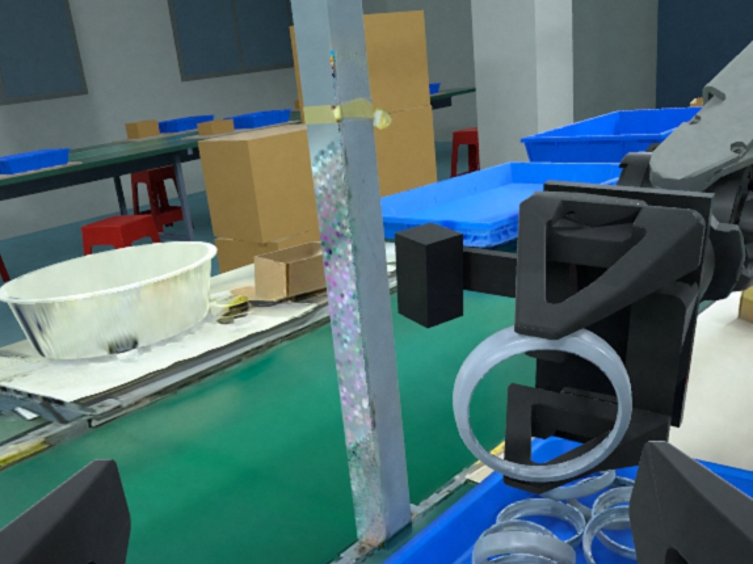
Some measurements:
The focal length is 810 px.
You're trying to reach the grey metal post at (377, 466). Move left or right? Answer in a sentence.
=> To line up with the grey metal post at (377, 466), the gripper must shift right.
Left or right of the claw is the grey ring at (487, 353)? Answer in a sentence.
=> The grey ring at (487, 353) lies to the gripper's right.
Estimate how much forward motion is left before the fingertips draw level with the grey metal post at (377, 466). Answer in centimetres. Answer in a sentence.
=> Counting only the direction the gripper points, the grey metal post at (377, 466) is ahead of the jaw tips by 31.5 centimetres.
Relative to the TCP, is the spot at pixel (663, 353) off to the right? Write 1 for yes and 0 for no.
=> 1
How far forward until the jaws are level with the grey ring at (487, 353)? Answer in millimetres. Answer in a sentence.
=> The grey ring at (487, 353) lies ahead of the gripper tips, along the gripper axis, by 133 millimetres.
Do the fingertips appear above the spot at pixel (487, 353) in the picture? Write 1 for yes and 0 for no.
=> 0.
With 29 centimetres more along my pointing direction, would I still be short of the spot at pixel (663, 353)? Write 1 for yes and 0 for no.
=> 0
